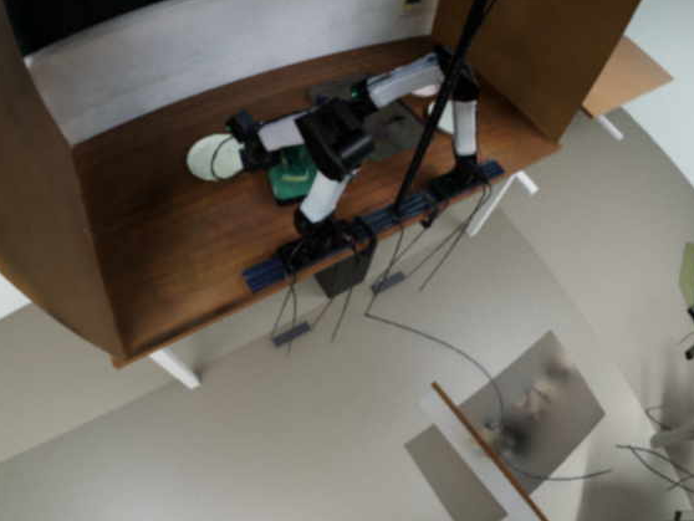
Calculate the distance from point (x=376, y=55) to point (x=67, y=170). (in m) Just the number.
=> 1.24
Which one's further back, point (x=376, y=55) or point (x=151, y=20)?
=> point (x=376, y=55)
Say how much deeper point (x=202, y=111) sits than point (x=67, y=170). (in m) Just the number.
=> 0.26
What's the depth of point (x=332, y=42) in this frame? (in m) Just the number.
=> 1.43
